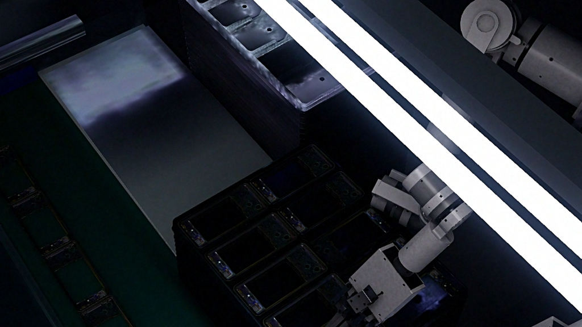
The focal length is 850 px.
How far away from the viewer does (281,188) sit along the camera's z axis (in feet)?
5.795

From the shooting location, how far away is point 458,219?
49.78 inches

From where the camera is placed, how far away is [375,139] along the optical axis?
6.849ft

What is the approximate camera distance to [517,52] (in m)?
1.402

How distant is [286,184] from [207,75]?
0.489 m

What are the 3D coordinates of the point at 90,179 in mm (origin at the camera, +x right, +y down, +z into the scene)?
(-477, 37, 2028)

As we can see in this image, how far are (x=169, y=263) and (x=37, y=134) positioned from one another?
1.695 ft

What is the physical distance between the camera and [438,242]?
51.20 inches

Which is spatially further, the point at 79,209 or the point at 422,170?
the point at 79,209

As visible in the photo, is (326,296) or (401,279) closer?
(401,279)

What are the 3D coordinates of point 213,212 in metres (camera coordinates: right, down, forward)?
(-0.157, 0.098, 1.724)

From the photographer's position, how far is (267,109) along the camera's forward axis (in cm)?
193.3

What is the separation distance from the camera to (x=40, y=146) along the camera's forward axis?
2.088m

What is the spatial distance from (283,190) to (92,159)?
1.836 ft

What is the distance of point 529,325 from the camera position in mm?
2167

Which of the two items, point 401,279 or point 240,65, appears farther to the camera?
point 240,65

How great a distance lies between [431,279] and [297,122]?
0.452 meters

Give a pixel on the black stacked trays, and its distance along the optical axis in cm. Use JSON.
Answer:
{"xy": [348, 238], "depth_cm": 168.8}
